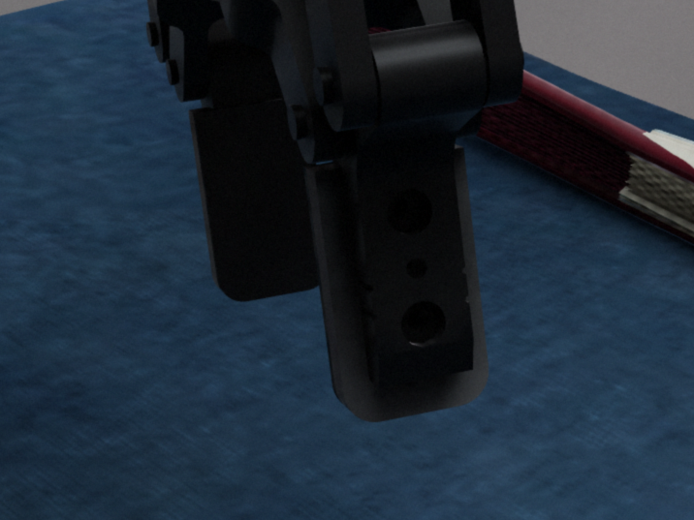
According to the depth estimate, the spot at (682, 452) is 20 in from the camera.
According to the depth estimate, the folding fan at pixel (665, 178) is 24 in from the camera.
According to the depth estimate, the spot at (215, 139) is 13 in from the camera.
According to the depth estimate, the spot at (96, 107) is 27 in from the camera.
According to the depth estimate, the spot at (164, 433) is 20 in from the camera.
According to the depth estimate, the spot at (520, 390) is 21 in from the camera.
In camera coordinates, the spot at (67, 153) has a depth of 26 in.
